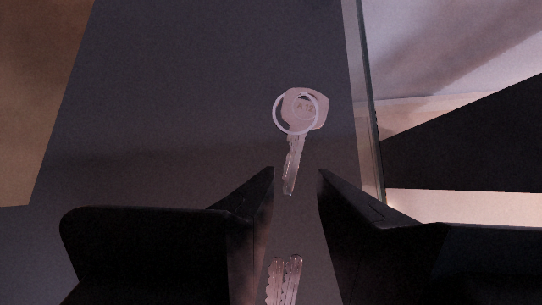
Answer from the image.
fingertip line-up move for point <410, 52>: right by 8.7 inches, up by 2.4 inches
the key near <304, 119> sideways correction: right by 0.2 inches
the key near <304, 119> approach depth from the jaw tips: 1.0 inches
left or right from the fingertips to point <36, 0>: left
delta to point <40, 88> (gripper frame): left by 5.3 inches, up by 1.5 inches, forward by 0.9 inches
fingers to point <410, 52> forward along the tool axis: 14.0 inches
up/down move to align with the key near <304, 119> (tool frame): up by 0.9 inches
